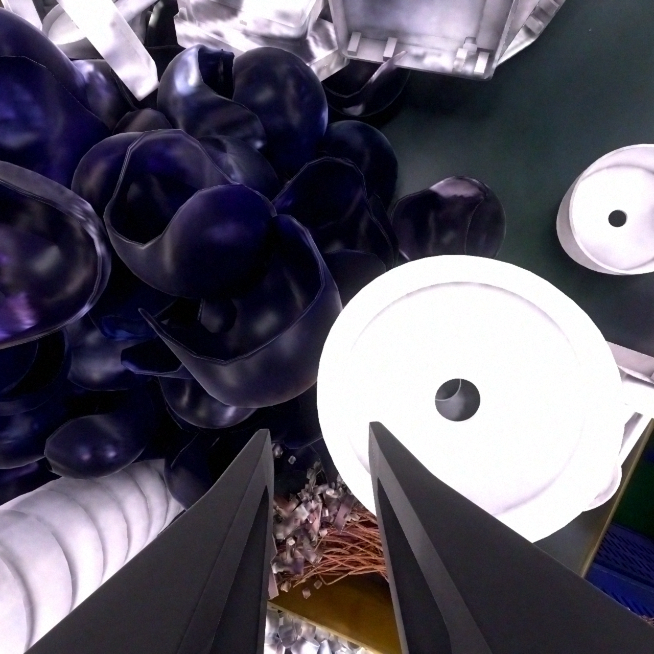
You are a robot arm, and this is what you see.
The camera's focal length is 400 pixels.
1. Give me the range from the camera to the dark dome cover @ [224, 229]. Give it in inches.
8.6
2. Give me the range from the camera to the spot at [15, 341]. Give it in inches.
9.1
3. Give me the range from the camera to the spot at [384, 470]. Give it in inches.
3.5
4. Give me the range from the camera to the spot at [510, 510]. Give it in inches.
5.7
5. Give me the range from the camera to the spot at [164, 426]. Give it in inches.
18.0
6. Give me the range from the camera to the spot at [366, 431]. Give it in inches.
5.9
